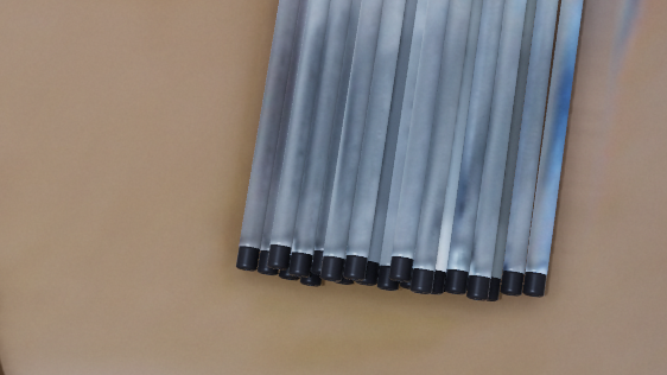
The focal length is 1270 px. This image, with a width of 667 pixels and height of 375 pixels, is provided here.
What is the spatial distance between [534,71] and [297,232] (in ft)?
0.41

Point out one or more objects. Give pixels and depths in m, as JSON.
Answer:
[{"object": "grey tube", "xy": [321, 125], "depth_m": 0.546}]

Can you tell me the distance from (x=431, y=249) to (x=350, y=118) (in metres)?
0.07

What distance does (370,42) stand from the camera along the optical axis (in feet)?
1.79

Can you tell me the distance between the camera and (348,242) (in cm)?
53.2

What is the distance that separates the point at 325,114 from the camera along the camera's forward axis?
54.7 centimetres

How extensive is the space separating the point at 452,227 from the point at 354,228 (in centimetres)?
4.3

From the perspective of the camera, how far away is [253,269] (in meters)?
0.55

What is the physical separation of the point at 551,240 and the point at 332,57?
12.3 centimetres

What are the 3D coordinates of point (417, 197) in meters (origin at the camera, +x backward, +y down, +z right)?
(-0.531, 0.004, 0.035)

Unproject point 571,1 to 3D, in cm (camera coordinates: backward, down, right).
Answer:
(-55.8, -8.2, 10.5)

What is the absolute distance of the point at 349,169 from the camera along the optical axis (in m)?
0.54

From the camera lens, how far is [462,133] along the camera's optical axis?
0.54m

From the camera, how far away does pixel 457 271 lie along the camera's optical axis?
1.743 feet

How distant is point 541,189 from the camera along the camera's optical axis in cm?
54.4
